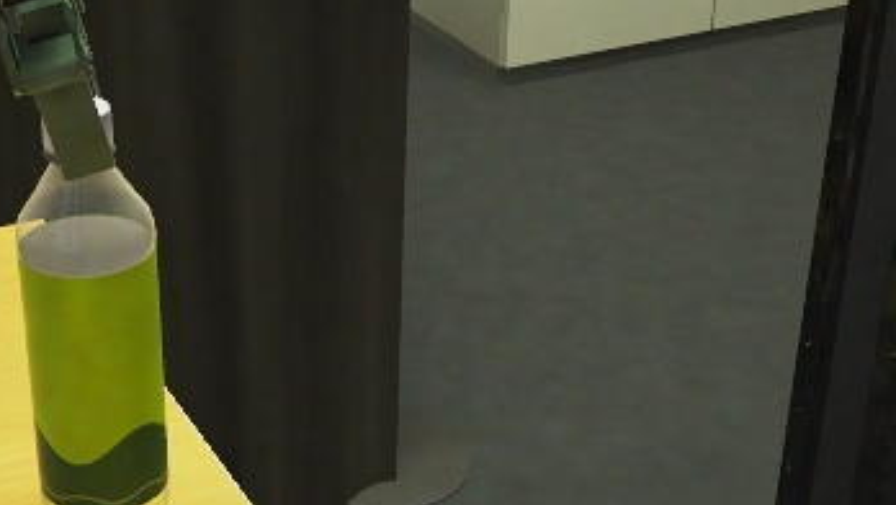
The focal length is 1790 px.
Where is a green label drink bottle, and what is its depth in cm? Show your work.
Pixel: (73, 341)
Edge pixels: (26, 354), (161, 346)
Apparent span = √((161 − 26)² + (354 − 346)²) = 135 px
Real span ≈ 6.2 cm
Distance from the camera = focal length × real span / apparent span = 1790 × 6.2 / 135 = 82.2 cm
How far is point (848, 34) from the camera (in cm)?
87.7
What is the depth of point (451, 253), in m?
2.744
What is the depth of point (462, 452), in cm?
225.5
